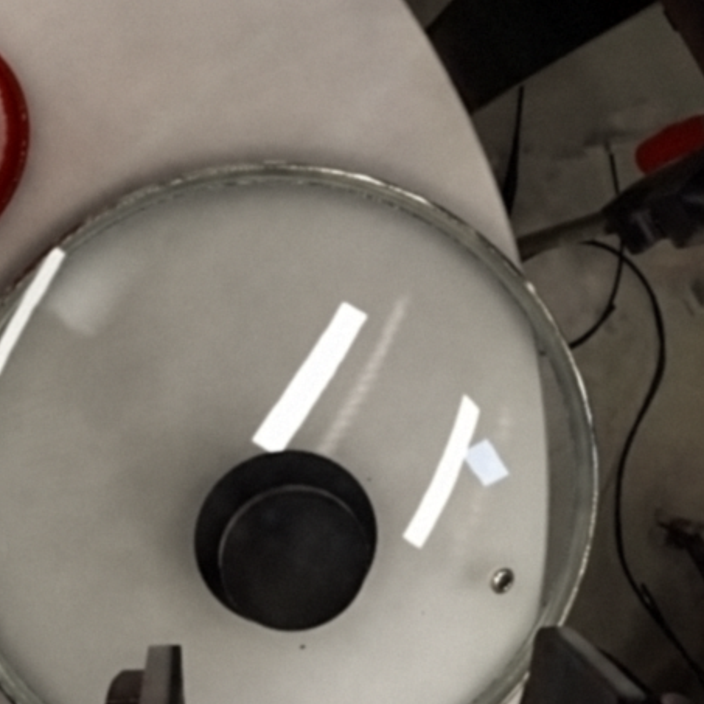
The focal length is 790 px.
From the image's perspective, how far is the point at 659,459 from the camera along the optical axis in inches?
45.91

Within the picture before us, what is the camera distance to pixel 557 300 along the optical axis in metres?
1.110

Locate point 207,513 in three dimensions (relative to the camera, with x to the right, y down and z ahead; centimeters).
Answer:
(-4.5, 5.1, 24.0)

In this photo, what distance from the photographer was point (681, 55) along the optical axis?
3.709ft

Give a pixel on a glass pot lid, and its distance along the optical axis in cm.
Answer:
(356, 440), 25.3 cm

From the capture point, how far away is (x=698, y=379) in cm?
117.0

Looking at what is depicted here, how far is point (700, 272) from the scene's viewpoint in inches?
45.59

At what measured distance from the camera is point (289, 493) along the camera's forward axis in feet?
0.736

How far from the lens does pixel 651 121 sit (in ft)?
3.692

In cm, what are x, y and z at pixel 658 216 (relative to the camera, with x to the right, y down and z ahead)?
(10.8, -5.0, 26.4)

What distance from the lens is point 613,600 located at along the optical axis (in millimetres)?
1171
